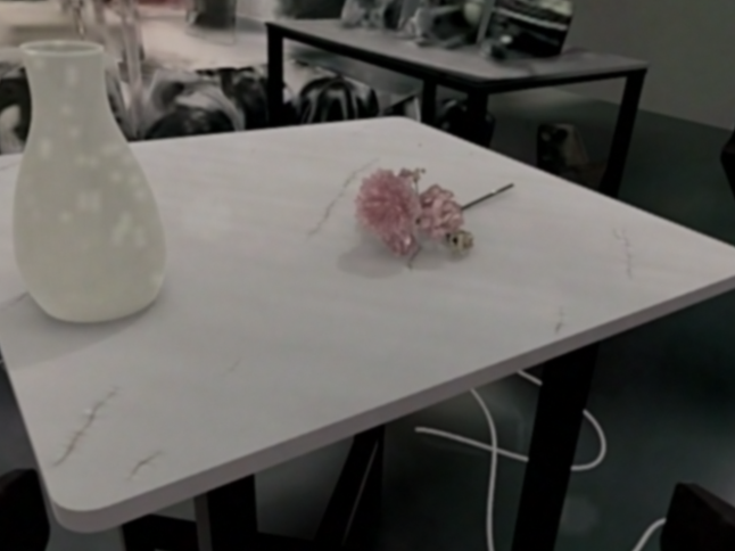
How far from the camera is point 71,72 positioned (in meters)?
0.491

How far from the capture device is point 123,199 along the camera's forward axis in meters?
0.525

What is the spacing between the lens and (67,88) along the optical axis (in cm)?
49.5

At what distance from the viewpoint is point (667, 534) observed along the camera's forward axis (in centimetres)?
10.9

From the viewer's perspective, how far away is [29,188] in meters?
0.512

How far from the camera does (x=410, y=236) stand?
692 millimetres

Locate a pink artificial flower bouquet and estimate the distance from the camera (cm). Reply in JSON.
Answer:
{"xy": [438, 206], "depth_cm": 67.2}

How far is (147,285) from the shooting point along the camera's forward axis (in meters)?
0.558

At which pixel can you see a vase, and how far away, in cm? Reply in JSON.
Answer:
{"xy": [85, 223], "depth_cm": 51.2}

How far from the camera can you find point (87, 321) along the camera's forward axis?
0.552 meters
